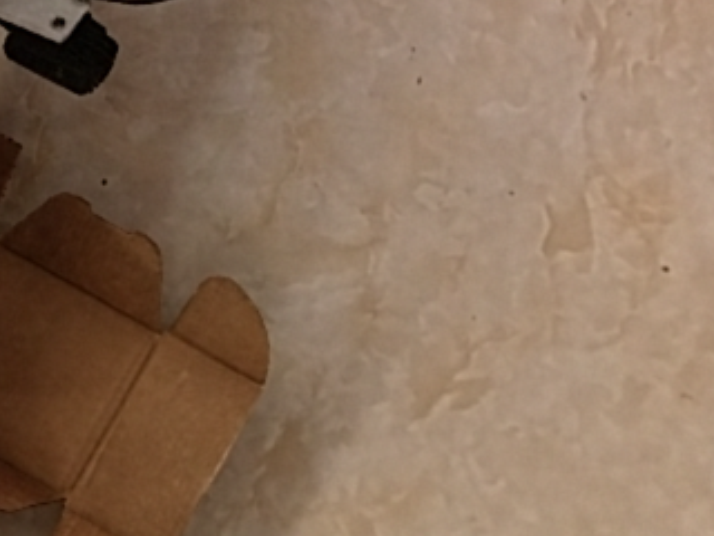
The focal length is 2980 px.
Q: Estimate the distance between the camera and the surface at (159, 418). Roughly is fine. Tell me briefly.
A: Depth: 1.5 m.
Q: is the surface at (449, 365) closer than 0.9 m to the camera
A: nope
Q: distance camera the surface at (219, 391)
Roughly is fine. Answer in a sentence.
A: It's about 1.5 m away.
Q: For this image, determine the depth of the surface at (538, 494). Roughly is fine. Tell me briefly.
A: 1.6 m.
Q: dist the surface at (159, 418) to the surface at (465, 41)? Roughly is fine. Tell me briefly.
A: Roughly 0.3 m in a straight line.
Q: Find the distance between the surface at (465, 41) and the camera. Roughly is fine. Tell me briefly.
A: Around 1.7 m.
